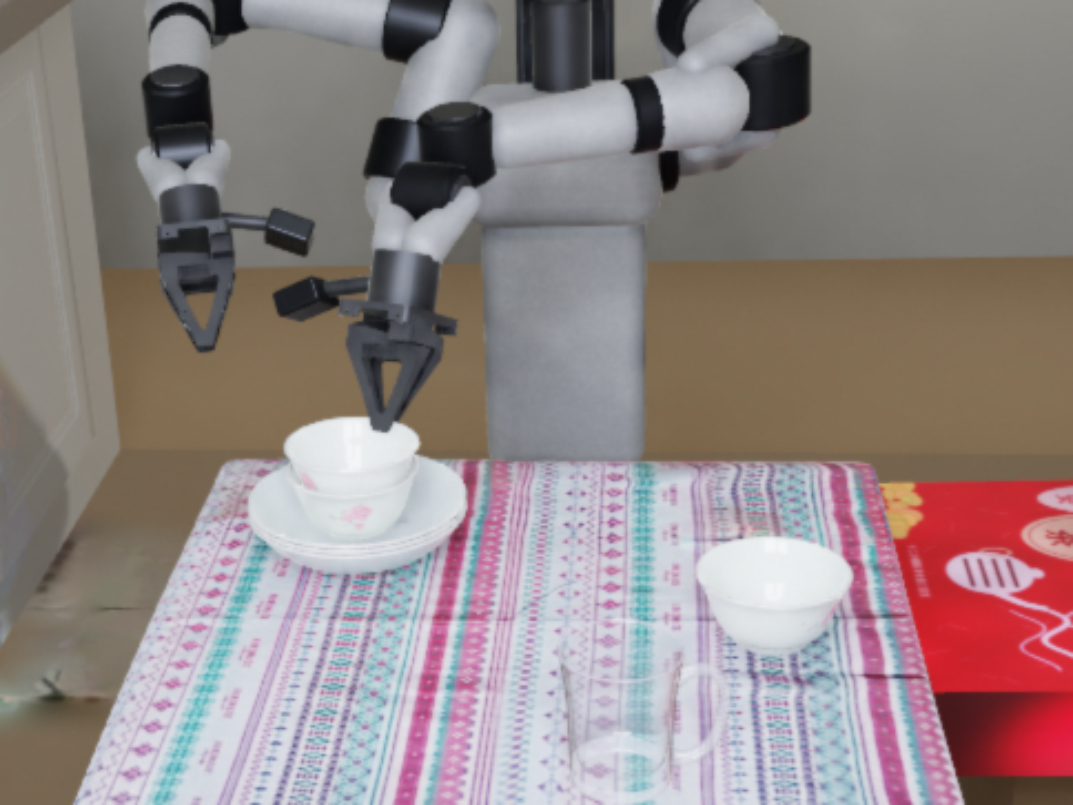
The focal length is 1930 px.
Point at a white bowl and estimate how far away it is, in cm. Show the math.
Pixel: (364, 462)
Edges: (285, 455), (412, 455)
Apparent size = 412 - 285 = 127 px
Physical size ≈ 10.0 cm
Depth = focal length × physical size / apparent size = 1930 × 10.0 / 127 = 152.0 cm
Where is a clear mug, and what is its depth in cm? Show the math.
Pixel: (619, 661)
Edges: (638, 618), (657, 795)
Apparent size = √((657 - 638)² + (795 - 618)²) = 178 px
Physical size ≈ 11.2 cm
Depth = focal length × physical size / apparent size = 1930 × 11.2 / 178 = 121.4 cm
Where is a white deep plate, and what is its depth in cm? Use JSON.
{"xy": [338, 564], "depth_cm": 149.9}
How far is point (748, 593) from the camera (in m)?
1.417
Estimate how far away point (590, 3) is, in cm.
192.2
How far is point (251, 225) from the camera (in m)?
1.739
